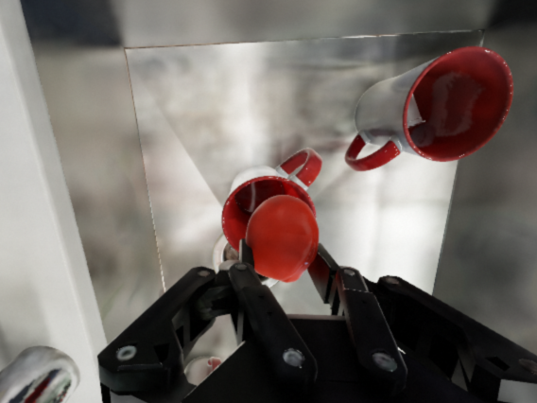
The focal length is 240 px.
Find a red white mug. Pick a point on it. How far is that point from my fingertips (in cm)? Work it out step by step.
Where the fingertips would meet: pixel (279, 253), depth ~ 16.9 cm
Red white mug: pixel (465, 109), depth ~ 23.5 cm
Forward = object depth - fingertip depth = 23.5 - 16.9 = 6.6 cm
Right of the fingertips ~ 19.1 cm
Down from the fingertips ~ -12.7 cm
Distance = sqrt(forward**2 + right**2 + down**2) = sqrt(6.6**2 + 19.1**2 + (-12.7)**2) = 23.9 cm
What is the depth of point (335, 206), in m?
0.347
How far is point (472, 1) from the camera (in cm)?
21.6
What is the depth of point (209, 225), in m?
0.352
